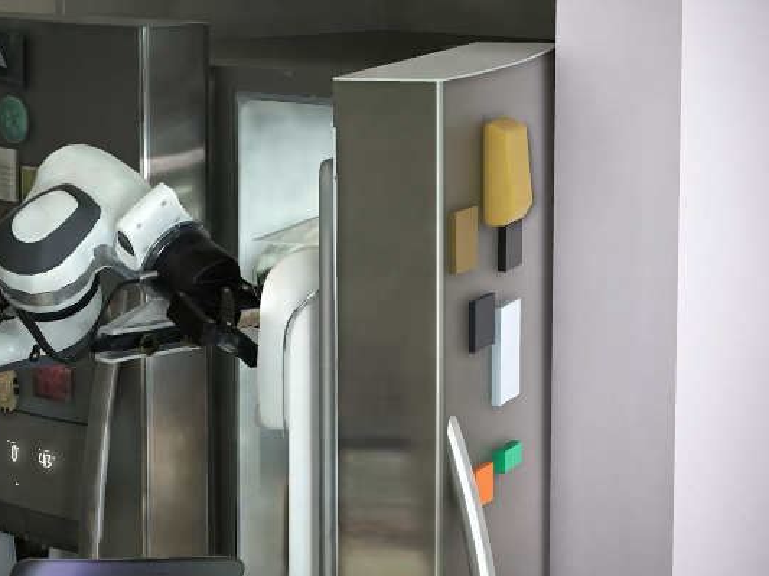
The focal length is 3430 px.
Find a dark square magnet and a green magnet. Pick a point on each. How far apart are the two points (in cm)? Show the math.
Dark square magnet: pixel (9, 48), depth ≈ 395.9 cm
Green magnet: pixel (7, 111), depth ≈ 397.8 cm
Difference across the image ≈ 7.2 cm
Depth difference = 397.8 − 395.9 = 1.9 cm
Total distance = √(difference across the image² + depth difference²) = √(7.2² + 1.9²) = 7.4 cm
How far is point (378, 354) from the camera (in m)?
3.053
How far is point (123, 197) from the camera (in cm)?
333.1
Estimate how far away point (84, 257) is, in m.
3.312
